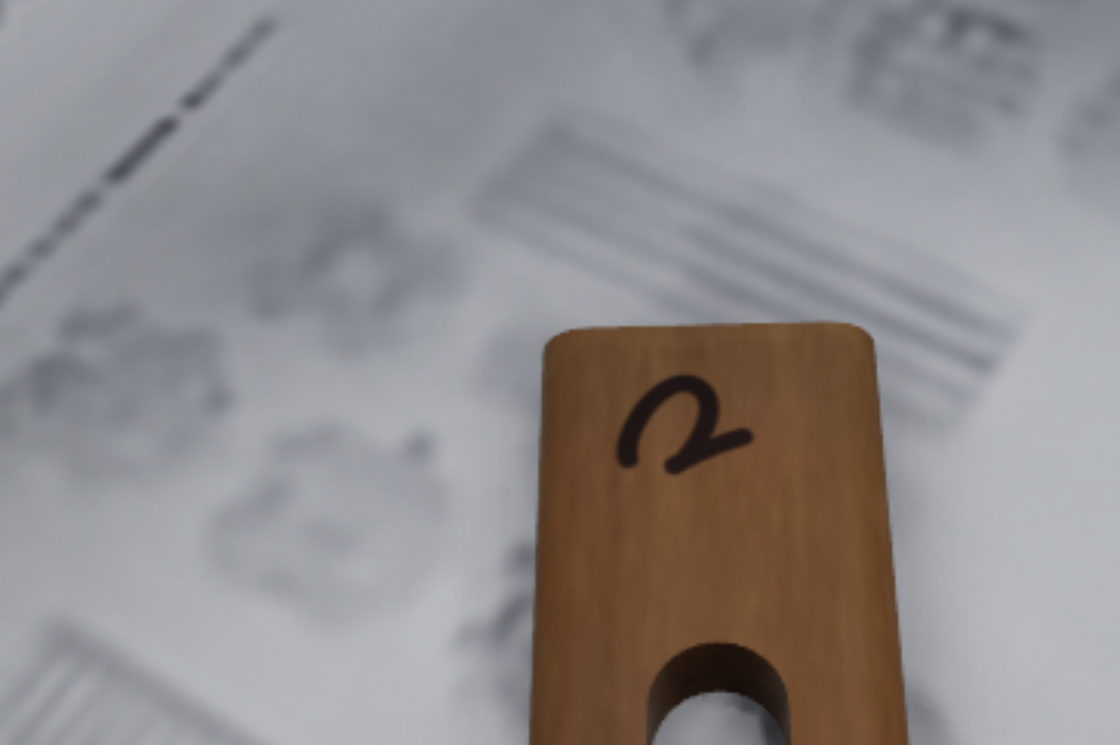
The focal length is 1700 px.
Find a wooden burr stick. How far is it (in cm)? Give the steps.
Pixel: (746, 589)
Edge pixels: (532, 675), (904, 675)
Apparent size = 904 − 532 = 372 px
True size ≈ 2.8 cm
Distance from the camera = focal length × true size / apparent size = 1700 × 2.8 / 372 = 12.8 cm
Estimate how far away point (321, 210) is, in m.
0.16
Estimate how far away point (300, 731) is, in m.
0.14
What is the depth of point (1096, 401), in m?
0.15
